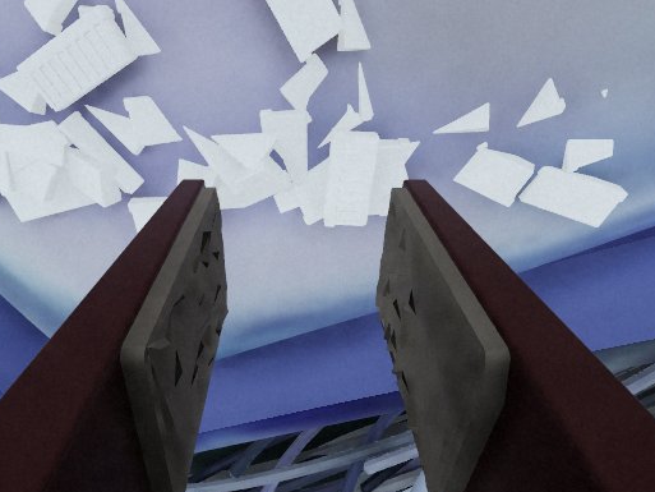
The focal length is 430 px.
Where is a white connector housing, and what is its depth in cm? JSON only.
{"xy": [355, 156], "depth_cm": 8.8}
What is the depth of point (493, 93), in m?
0.08
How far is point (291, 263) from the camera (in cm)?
12.1
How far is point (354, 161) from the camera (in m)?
0.09
